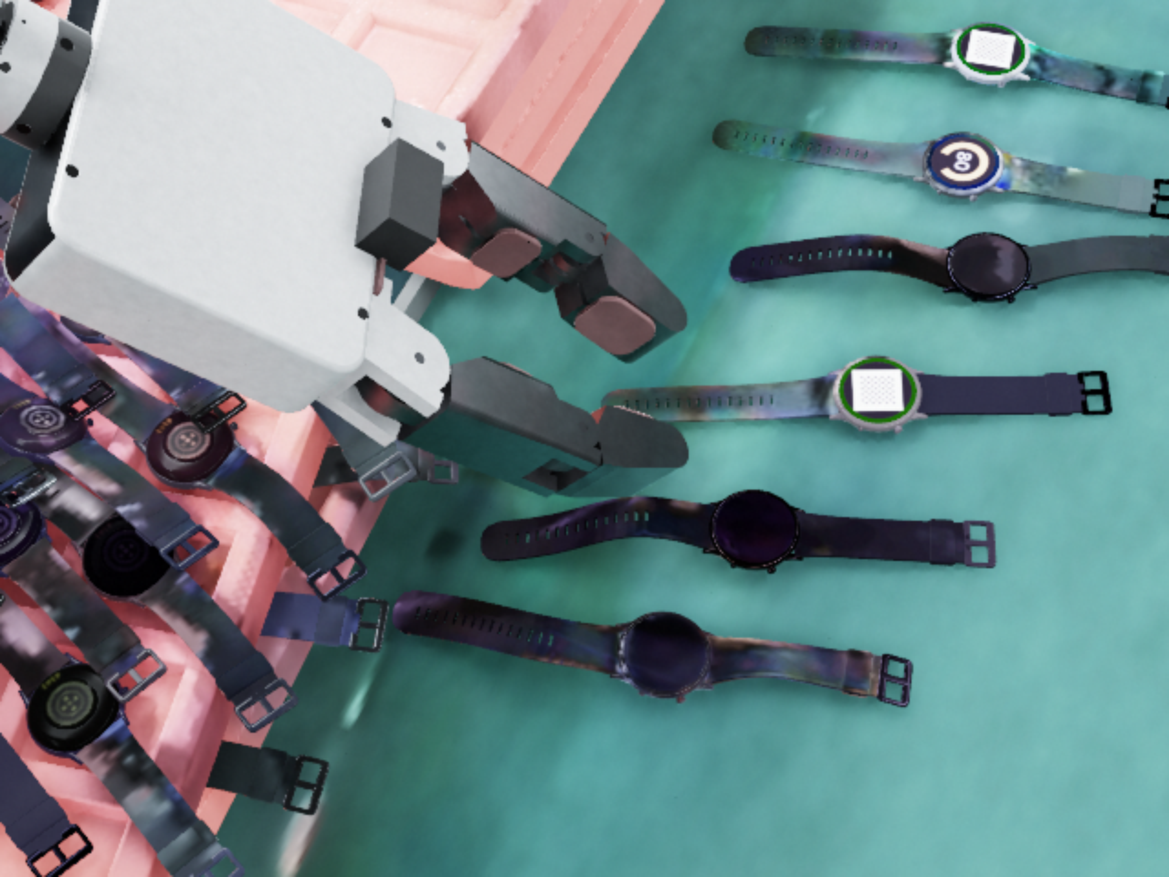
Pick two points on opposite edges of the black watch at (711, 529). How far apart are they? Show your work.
Physical span: about 23.4 cm
Edges: (513, 520), (995, 542)
Apparent span = sqrt((995 - 513)^2 + (542 - 520)^2) = 483 px
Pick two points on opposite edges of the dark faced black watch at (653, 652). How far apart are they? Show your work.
Physical span: about 25.0 cm
Edges: (394, 603), (909, 702)
Apparent span = sqrt((909 - 394)^2 + (702 - 603)^2) = 524 px
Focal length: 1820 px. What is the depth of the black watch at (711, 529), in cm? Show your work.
Depth = focal length * physical span / apparent span = 1820 * 23.4 / 483 = 88.2 cm
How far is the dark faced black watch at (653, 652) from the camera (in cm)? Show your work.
Depth = focal length * physical span / apparent span = 1820 * 25.0 / 524 = 86.8 cm
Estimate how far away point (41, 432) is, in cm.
86.7
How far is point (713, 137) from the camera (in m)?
1.026
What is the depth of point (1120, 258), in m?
0.940
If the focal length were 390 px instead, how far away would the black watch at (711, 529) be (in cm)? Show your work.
Depth = focal length * physical span / apparent span = 390 * 23.4 / 483 = 18.9 cm
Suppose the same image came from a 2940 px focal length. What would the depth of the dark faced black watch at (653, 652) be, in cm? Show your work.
Depth = focal length * physical span / apparent span = 2940 * 25.0 / 524 = 140.3 cm
